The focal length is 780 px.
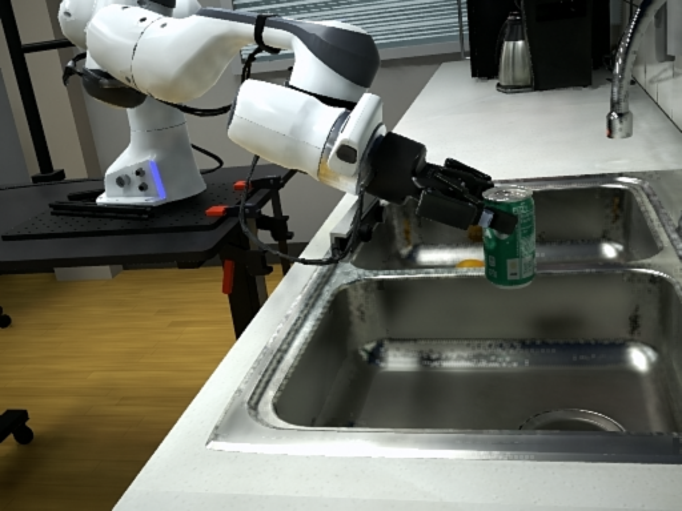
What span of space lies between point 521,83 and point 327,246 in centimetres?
129.8

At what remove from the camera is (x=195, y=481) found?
0.641 m

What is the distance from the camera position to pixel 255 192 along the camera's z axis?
1.642 metres

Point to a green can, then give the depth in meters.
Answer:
(520,261), 0.851 meters

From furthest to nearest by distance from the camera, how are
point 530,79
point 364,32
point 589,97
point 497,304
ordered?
1. point 530,79
2. point 589,97
3. point 497,304
4. point 364,32

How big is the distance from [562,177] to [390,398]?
22.88 inches

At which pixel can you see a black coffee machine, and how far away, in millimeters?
[554,51], 2152 millimeters

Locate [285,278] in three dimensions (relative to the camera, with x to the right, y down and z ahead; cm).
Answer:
(-7.5, 3.2, 105.6)

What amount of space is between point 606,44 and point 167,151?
1.531 m

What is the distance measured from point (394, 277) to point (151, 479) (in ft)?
1.530

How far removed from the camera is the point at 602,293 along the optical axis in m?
0.968

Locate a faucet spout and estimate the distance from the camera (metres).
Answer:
[624,59], 0.738 metres

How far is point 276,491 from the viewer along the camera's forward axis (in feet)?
2.015

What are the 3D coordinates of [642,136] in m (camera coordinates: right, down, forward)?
(0.608, -0.240, 1.564)

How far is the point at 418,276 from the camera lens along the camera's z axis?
1.016 metres

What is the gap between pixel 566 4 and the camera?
2.101 meters

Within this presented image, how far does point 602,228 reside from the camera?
1.315 m

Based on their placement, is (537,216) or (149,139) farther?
(149,139)

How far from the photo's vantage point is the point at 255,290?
1.649 m

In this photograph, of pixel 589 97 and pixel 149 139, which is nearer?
pixel 149 139

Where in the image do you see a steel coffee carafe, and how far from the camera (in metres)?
[506,43], 2.242 metres
